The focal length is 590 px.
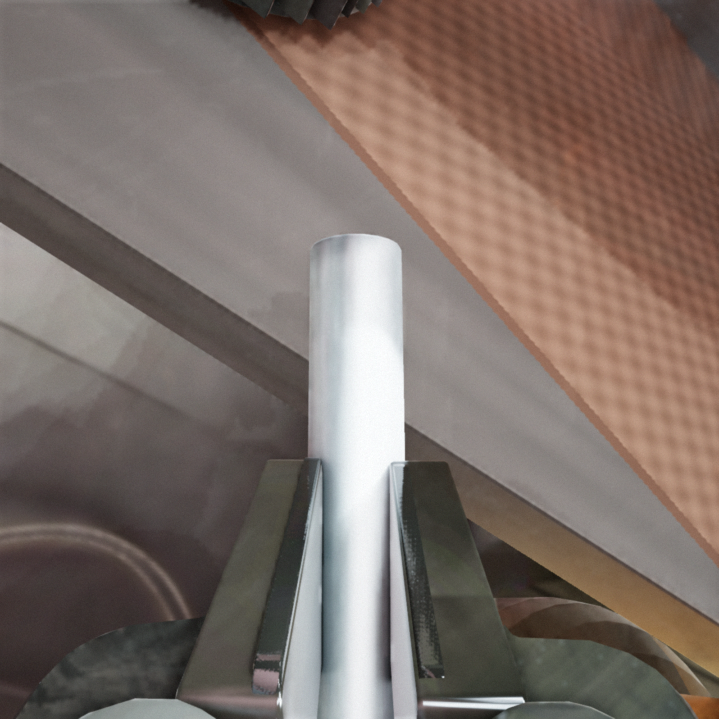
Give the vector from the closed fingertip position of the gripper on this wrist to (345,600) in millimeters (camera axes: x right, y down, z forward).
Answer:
(-1, 5, -8)

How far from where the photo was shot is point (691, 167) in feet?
1.062

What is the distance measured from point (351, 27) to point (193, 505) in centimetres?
30.1

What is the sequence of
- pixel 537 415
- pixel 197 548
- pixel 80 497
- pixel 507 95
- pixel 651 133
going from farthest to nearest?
pixel 197 548, pixel 80 497, pixel 651 133, pixel 507 95, pixel 537 415

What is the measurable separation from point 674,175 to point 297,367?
25.5 centimetres

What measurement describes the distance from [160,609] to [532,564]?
33.5cm

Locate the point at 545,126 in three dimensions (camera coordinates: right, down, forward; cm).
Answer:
(8.0, -10.1, 25.6)

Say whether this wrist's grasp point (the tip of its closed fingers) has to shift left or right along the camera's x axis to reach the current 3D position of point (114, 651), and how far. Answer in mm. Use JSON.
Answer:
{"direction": "left", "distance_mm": 18}

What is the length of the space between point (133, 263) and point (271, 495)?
0.320ft

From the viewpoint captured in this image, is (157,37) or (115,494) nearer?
(157,37)

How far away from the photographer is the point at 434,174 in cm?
20.4

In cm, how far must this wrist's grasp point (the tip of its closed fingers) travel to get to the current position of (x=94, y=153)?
11.4

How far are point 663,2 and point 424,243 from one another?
0.343 metres

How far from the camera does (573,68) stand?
0.953 feet

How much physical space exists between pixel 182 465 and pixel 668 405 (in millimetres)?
296

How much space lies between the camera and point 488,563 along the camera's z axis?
0.516 metres

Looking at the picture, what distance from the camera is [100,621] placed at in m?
0.343

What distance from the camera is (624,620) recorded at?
33.6cm

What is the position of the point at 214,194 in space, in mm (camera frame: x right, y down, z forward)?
(-37, -43, 154)

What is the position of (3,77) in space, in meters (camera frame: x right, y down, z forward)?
(-0.081, -0.064, 0.135)

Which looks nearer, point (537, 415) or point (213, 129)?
point (213, 129)

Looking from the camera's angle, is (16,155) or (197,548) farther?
(197,548)

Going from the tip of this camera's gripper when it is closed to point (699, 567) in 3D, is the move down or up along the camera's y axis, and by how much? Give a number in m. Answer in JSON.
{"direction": "down", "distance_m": 0.049}

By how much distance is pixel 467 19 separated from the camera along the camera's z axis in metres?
0.253

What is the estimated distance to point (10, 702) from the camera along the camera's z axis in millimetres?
309

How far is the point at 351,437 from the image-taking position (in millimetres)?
69

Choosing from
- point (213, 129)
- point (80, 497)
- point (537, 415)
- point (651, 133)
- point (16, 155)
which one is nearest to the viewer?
point (16, 155)
